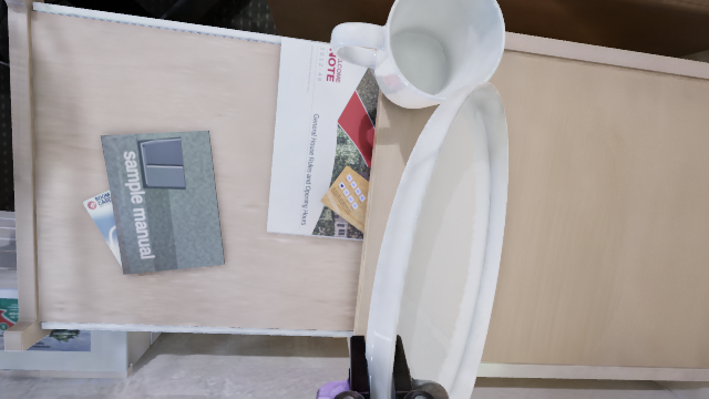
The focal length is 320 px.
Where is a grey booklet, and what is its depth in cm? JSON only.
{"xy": [162, 228], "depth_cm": 36.1}
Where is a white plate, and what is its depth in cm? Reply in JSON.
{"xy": [461, 252], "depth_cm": 25.3}
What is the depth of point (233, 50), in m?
0.349
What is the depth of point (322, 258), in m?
0.392
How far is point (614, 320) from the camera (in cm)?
40.6
